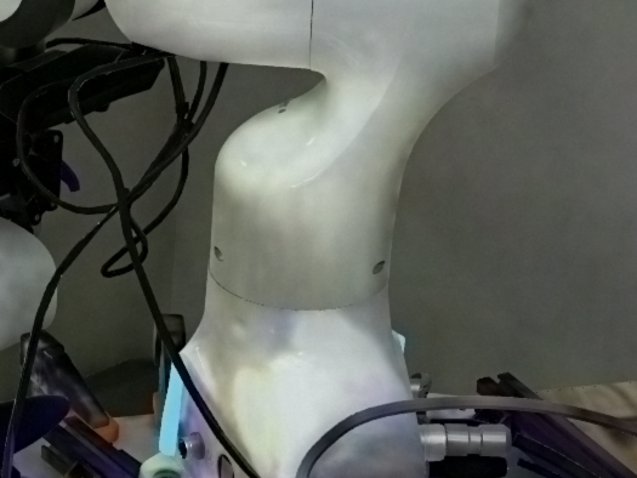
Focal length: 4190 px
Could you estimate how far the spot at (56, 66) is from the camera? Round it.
9 feet
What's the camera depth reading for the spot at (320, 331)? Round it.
8 feet
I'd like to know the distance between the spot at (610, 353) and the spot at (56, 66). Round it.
2 feet
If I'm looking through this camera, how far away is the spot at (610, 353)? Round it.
10 feet
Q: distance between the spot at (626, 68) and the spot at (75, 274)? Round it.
2 feet
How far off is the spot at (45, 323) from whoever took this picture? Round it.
10 feet
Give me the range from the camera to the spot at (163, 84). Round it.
11 feet
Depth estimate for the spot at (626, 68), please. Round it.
10 feet
